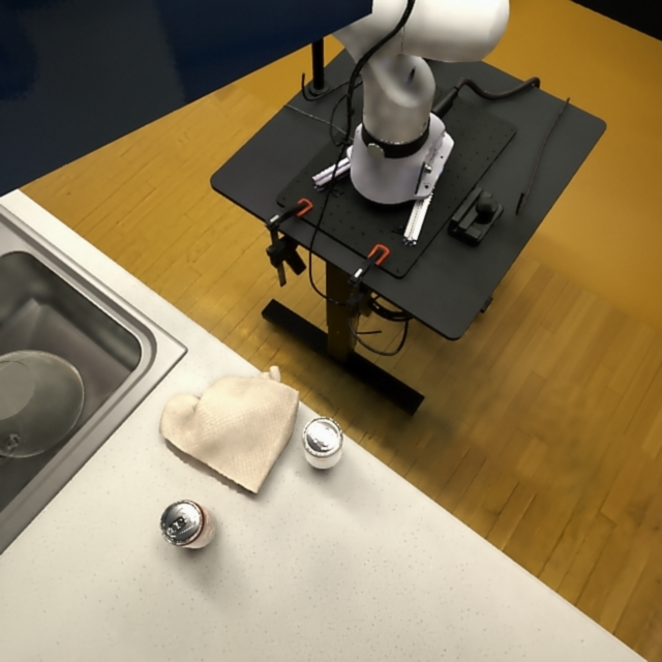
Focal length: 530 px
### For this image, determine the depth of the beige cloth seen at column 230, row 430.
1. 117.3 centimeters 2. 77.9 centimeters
2.

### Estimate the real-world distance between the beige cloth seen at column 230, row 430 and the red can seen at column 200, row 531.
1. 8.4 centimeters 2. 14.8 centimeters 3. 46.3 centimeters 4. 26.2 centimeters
2.

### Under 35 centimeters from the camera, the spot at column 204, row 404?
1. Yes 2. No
2.

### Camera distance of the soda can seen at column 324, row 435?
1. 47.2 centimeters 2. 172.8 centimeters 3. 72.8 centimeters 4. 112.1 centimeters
3.

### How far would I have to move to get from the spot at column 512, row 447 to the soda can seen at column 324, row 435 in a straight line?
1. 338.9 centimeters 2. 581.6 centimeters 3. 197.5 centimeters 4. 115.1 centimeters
4.

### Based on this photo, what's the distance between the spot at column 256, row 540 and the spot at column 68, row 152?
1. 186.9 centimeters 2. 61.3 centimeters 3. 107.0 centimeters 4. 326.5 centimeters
2.

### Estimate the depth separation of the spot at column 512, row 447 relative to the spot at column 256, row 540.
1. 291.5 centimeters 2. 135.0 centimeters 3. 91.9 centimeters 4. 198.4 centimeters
3.

